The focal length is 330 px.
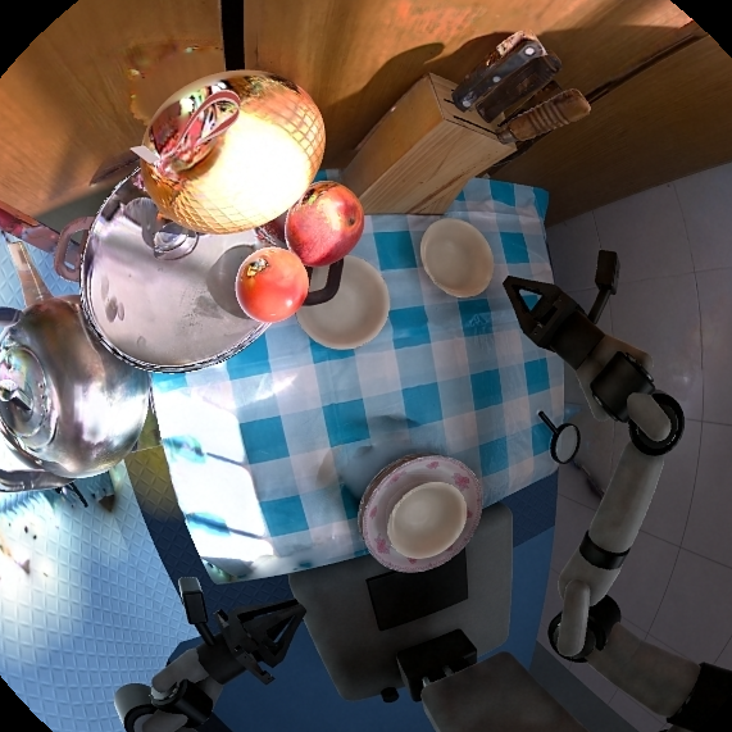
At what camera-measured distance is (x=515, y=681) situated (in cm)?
29.5

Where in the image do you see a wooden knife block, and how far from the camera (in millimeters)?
(413, 157), 291 millimeters

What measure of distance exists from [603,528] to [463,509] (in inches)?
7.52

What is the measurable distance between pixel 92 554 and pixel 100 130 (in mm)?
726

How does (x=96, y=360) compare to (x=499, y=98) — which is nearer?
(x=499, y=98)

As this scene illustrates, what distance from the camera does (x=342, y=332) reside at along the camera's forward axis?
0.407 m

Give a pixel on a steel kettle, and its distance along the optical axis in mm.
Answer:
[99, 441], 275 mm

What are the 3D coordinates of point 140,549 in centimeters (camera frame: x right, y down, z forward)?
(-53.2, 42.1, 56.1)

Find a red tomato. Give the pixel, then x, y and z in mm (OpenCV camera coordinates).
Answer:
(268, 276), at (-80, -74, 256)

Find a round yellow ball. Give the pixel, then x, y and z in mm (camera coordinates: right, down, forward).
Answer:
[230,144], at (-89, -144, 168)

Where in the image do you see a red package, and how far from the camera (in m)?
(33, 236), 0.310 m

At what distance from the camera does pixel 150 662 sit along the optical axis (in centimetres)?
42.0

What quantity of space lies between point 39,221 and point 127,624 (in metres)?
0.795

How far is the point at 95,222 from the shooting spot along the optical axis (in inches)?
10.41

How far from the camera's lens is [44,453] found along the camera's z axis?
0.226 meters

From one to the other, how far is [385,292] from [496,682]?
23.54 inches

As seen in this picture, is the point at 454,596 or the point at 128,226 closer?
the point at 128,226

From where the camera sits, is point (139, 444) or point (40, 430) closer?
point (40, 430)

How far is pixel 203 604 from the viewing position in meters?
0.246

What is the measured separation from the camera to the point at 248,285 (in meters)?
0.258

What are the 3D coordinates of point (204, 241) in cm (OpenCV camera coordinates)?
(-16.0, -12.4, 28.5)

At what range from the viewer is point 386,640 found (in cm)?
51.1

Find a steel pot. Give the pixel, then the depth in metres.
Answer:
[63,273], 0.258 metres
